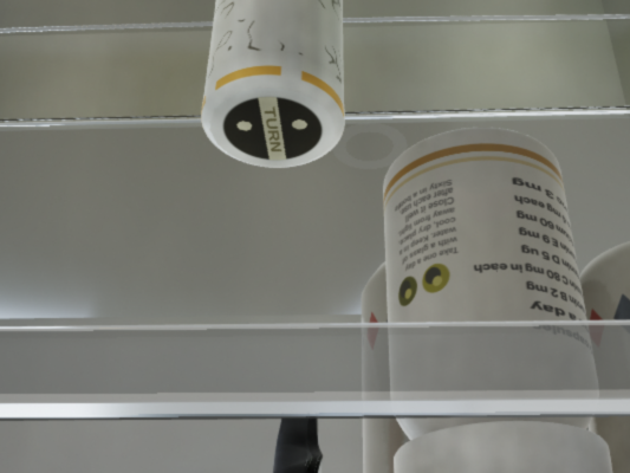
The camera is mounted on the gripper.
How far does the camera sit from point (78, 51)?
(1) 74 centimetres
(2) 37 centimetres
2
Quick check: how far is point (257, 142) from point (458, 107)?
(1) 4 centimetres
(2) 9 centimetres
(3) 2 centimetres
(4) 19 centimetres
4
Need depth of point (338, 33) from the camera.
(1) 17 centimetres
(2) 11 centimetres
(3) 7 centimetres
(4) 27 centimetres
1
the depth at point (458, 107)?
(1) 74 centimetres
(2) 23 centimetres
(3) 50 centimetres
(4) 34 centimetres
4
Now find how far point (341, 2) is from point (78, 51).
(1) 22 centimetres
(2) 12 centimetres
1
